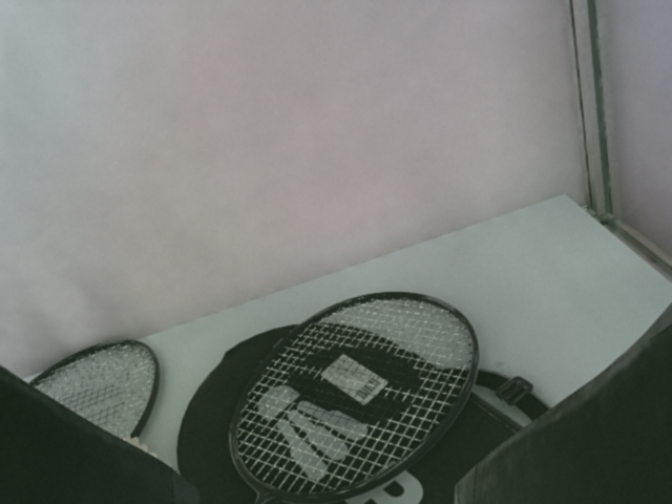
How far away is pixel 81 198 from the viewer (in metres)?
0.646

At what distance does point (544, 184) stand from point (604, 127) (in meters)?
0.094

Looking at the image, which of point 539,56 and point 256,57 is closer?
point 256,57

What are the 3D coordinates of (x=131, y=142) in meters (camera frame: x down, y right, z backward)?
(-0.117, -0.217, -0.625)

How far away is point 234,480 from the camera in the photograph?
0.472 metres

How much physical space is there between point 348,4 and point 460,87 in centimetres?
15.2

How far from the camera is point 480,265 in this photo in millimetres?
641

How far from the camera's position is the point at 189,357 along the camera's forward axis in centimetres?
66.4

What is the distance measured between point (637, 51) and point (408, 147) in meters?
0.243

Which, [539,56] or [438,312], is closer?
[438,312]

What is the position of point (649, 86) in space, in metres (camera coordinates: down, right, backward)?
(-0.159, 0.301, -0.564)

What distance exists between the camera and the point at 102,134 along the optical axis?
61.7 cm

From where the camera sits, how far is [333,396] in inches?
20.37

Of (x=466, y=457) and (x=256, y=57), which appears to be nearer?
(x=466, y=457)

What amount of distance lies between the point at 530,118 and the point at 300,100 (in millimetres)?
265

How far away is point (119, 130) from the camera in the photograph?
0.617 meters

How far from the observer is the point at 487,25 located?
0.618 meters
